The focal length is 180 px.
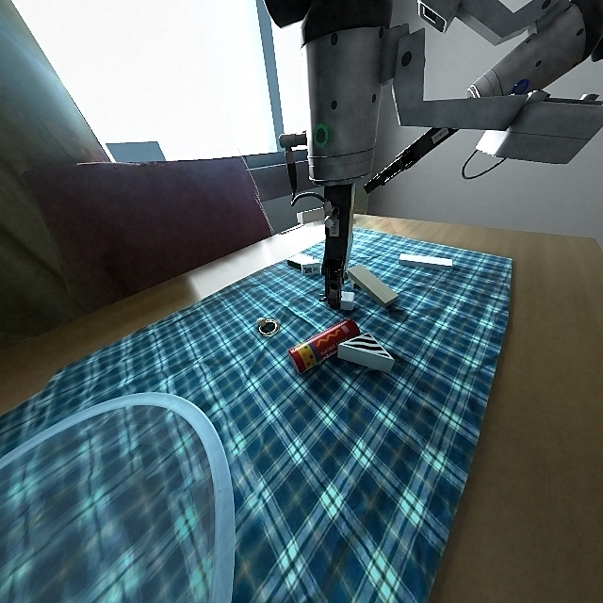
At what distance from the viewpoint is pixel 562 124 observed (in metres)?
0.10

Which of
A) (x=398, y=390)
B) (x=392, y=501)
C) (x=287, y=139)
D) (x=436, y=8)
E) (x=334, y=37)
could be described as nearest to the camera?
(x=334, y=37)

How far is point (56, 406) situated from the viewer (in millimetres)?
202

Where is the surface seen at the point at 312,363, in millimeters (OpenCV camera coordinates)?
(12, 68, 192)

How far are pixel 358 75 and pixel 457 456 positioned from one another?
278mm

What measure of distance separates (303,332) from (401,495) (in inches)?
6.75

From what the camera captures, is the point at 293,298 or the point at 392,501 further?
the point at 293,298

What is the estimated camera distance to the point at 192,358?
0.23 metres

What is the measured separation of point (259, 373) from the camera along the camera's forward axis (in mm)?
209

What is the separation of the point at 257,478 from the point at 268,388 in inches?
2.77

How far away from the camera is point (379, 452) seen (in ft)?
0.47

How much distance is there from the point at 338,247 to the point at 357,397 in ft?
0.52

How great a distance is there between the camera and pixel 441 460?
0.450 feet

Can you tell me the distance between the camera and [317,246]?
0.48 meters

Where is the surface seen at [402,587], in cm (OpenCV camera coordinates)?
(5.8, 16.2, 10.0)

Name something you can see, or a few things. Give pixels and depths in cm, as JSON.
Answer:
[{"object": "red candy tube", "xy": [302, 352], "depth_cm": 19.1}, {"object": "beige block", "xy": [366, 277], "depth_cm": 29.7}, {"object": "white striped triangle block", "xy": [376, 354], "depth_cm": 18.3}]

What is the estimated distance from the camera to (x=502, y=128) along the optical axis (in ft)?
0.37

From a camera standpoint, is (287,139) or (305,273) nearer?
(287,139)
